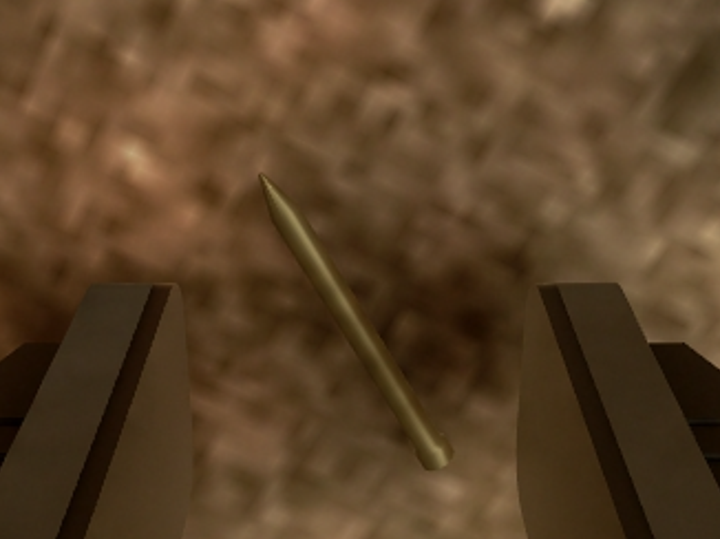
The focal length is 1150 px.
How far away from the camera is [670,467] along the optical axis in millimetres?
71

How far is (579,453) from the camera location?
77 mm

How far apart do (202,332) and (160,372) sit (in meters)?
0.021

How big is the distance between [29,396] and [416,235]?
3.7 centimetres

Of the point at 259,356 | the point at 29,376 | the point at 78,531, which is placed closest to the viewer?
the point at 78,531

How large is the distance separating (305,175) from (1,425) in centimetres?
3.4

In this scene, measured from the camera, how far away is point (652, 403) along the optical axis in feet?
0.253

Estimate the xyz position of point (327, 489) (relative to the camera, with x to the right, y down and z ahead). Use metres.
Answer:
(-0.003, 0.022, 0.116)

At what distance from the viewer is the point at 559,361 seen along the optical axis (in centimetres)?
8.3

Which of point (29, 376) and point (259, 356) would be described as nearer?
point (29, 376)

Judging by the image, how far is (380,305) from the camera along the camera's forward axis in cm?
10.6

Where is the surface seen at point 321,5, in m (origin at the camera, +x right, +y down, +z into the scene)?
(-0.003, -0.022, 0.093)

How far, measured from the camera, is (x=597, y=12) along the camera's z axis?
0.093 meters

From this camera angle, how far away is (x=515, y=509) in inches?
4.62

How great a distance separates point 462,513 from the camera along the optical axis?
11.8 cm

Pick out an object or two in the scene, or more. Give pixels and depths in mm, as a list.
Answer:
- metal nail (383, 367): 105 mm

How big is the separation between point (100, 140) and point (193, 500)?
0.039 m
